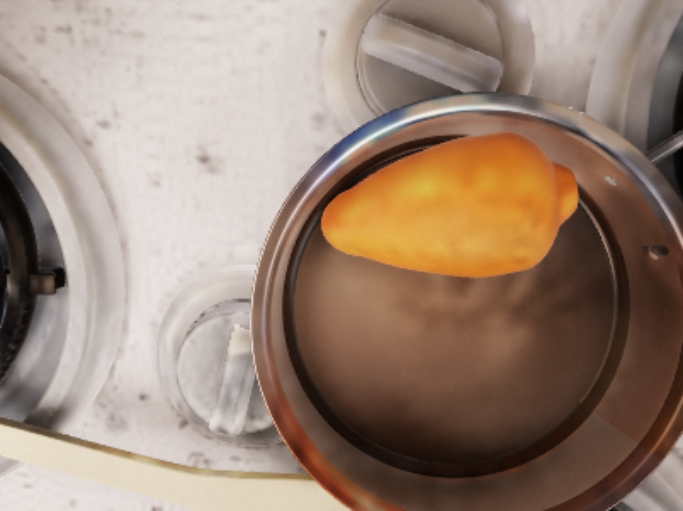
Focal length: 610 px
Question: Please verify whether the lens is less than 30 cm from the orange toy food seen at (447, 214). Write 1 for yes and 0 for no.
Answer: 1

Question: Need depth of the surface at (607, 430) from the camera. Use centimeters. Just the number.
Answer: 14.8

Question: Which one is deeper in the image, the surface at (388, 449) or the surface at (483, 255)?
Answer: surface at (388, 449)

